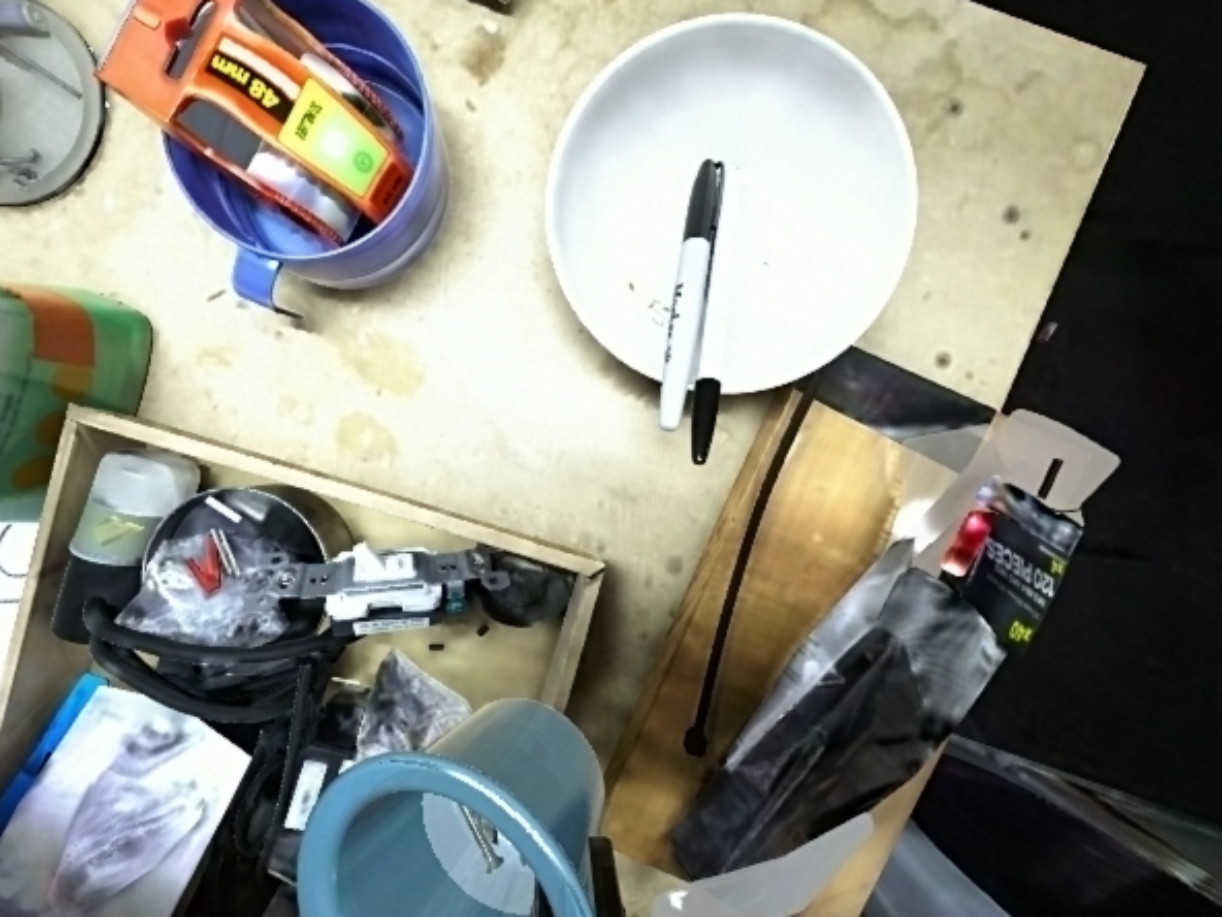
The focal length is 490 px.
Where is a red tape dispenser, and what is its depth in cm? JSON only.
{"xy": [292, 135], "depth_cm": 17.9}
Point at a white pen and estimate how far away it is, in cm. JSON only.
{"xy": [709, 362], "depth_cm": 19.0}
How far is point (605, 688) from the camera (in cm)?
25.6
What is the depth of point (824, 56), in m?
0.189
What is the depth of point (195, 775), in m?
0.213
